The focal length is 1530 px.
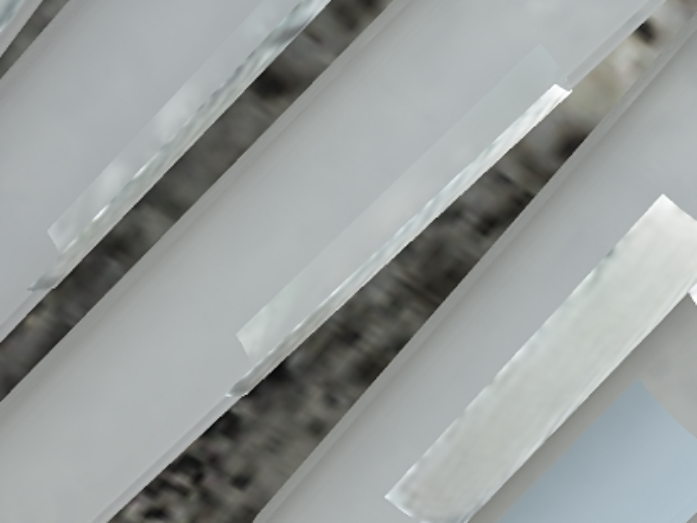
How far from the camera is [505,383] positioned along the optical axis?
136mm

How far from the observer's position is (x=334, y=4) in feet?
0.45

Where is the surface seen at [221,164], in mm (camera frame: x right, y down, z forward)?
(-12, -9, 143)

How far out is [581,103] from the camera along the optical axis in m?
0.14

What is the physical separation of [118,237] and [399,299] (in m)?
0.03

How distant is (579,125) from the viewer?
14.3 cm

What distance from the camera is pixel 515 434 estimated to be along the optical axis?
0.454 ft

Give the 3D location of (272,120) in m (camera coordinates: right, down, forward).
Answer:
(-0.007, -0.013, 0.142)

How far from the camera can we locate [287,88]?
5.53 inches

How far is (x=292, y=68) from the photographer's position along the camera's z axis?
140mm

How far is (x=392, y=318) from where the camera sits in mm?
151

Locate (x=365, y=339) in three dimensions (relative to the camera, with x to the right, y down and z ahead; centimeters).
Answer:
(0.2, 0.8, 15.2)

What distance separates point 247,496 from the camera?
15.9cm

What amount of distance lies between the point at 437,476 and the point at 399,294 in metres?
0.02
